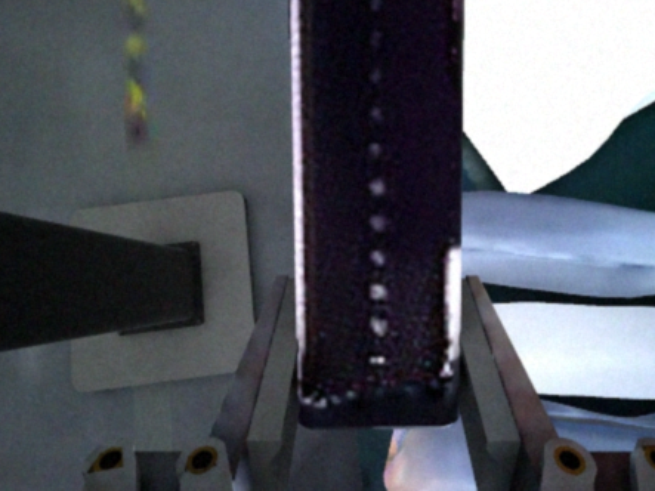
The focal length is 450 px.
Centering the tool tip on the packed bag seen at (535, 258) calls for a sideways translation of nine centimetres to the right.
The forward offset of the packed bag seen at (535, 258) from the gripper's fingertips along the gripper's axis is seven centimetres.
